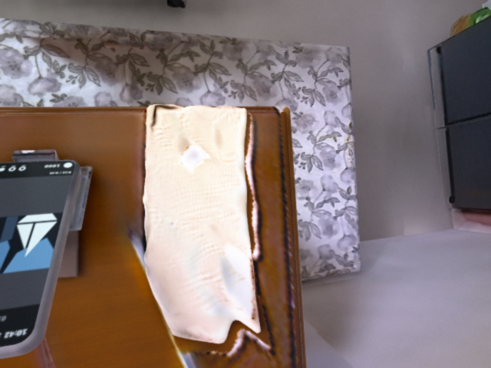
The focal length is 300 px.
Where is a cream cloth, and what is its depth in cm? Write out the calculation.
Position in the image: (196, 255)
Opposite edges: (190, 105), (205, 341)
Apparent size = √((205 − 190)² + (341 − 105)²) = 236 px
Real size ≈ 25.3 cm
Depth = focal length × real size / apparent size = 300 × 25.3 / 236 = 32.2 cm
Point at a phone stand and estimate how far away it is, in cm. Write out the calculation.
Position in the image: (69, 252)
Opposite edges: (67, 277), (89, 166)
Apparent size = √((89 − 67)² + (277 − 166)²) = 113 px
Real size ≈ 10.9 cm
Depth = focal length × real size / apparent size = 300 × 10.9 / 113 = 28.9 cm
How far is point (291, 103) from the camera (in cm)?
89.5
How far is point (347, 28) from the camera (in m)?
1.49
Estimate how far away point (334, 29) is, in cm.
146.8
